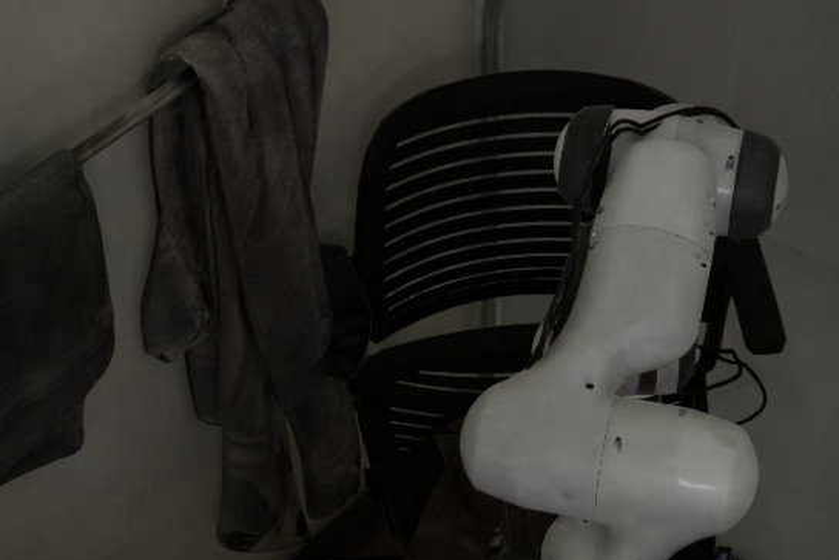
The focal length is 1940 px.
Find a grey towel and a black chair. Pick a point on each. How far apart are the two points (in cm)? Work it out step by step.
Grey towel: pixel (269, 60), depth ~ 209.7 cm
Black chair: pixel (353, 278), depth ~ 242.8 cm
Difference in the image plane ~ 22.9 cm
Depth difference = 242.8 - 209.7 = 33.1 cm
Straight-line distance = sqrt(difference in the image plane**2 + depth difference**2) = sqrt(22.9**2 + 33.1**2) = 40.2 cm
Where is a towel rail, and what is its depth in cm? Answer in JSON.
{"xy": [151, 105], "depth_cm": 203.5}
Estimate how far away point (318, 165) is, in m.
2.477
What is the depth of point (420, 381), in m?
2.666
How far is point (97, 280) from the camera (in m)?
2.056
